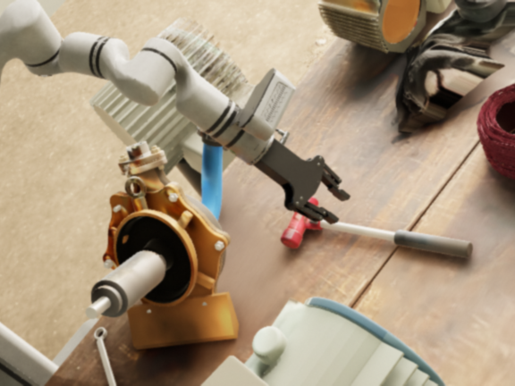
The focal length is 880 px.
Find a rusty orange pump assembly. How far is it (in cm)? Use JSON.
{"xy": [169, 250], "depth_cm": 131.1}
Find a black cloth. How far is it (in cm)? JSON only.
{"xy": [446, 46], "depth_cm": 137.0}
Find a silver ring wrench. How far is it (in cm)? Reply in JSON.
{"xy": [105, 359], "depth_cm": 137.4}
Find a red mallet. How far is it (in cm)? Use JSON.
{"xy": [294, 239], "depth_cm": 134.0}
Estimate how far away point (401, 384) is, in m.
0.932
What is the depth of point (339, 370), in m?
0.946
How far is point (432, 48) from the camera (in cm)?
136.6
